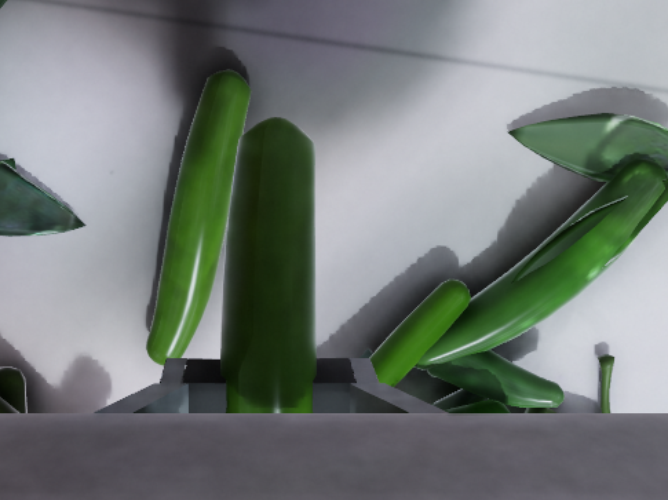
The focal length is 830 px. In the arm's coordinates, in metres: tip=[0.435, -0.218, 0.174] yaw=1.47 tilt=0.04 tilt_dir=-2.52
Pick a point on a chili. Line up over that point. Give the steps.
Chili: at (525, 305)
Spot straight below the gripper: (270, 257)
Gap right in the image ≈ 0.094 m
Gap up in the image ≈ -0.012 m
Image right, in the arm's axes = (cos(yaw), sin(yaw)) = (cos(1.47), sin(1.47)) = (0.101, 0.995)
Image up, in the arm's axes = (-sin(yaw), cos(yaw)) = (-0.995, 0.101)
Move = gap right × image right + gap up × image up = 0.094 × (0.101, 0.995) + (-0.012) × (-0.995, 0.101) = (0.021, 0.092) m
Goal = tip + move = (0.435, -0.218) + (0.021, 0.092) = (0.456, -0.126) m
Distance to move = √(0.021² + 0.092²) = 0.094 m
Lined up already (within 0.02 m)? 0.094 ≥ 0.02, so no
